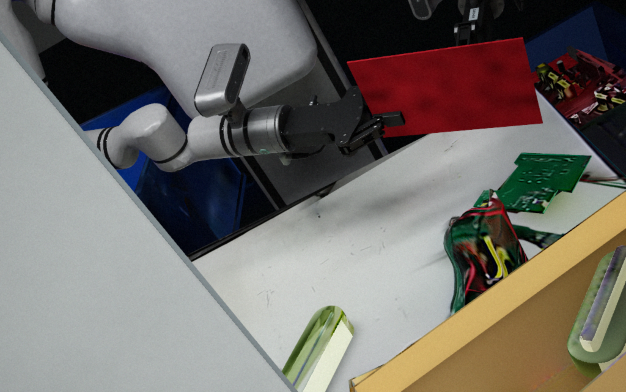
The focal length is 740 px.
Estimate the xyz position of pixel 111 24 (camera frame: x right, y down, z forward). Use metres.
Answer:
(-0.257, -0.219, 0.941)

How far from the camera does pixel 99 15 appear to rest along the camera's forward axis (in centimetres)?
93.5

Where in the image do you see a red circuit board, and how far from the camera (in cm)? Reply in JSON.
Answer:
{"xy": [429, 88], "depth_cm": 77.6}

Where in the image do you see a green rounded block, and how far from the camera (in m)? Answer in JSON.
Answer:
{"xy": [318, 359], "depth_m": 0.805}

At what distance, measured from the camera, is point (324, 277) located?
0.957 meters

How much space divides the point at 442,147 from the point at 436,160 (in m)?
0.027

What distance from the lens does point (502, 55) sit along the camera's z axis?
0.716 meters

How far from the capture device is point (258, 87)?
100.4 centimetres

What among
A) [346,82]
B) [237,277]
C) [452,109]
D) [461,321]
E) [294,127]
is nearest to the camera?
[461,321]

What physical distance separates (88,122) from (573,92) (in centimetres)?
110.0

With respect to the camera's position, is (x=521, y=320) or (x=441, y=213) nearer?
(x=521, y=320)

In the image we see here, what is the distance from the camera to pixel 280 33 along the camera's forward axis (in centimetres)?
96.8

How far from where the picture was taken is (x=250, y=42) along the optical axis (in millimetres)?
968

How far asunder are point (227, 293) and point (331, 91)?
1.294 ft

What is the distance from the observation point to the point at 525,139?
97.0cm

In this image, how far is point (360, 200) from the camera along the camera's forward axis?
1044 millimetres

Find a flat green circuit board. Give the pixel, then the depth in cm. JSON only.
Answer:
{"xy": [546, 170], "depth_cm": 85.5}

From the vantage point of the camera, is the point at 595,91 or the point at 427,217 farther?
the point at 595,91

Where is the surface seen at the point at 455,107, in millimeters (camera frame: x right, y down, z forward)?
(154, -95, 792)

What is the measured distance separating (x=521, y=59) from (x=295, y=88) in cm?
54.9
